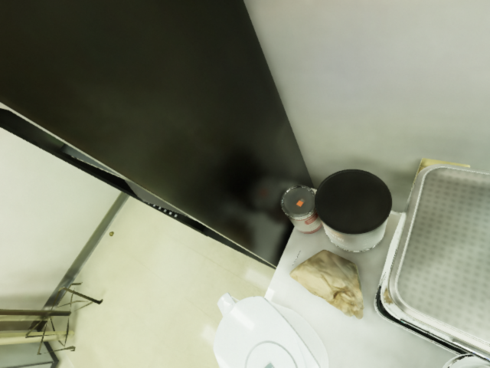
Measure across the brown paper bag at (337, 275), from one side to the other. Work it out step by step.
Real span ~ 11.3 cm
Edge pixels: (323, 298), (348, 259)
Apparent span = sqrt((348 - 323)**2 + (298 - 259)**2) = 46 px
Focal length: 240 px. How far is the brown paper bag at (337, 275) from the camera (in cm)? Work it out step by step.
Depth = focal length * real span / apparent span = 240 * 11.3 / 46 = 59.0 cm
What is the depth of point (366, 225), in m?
0.492
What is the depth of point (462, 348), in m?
0.287
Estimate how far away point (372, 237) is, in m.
0.532
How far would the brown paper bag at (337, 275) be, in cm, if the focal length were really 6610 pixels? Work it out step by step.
Depth = focal length * real span / apparent span = 6610 * 11.3 / 46 = 1623.8 cm
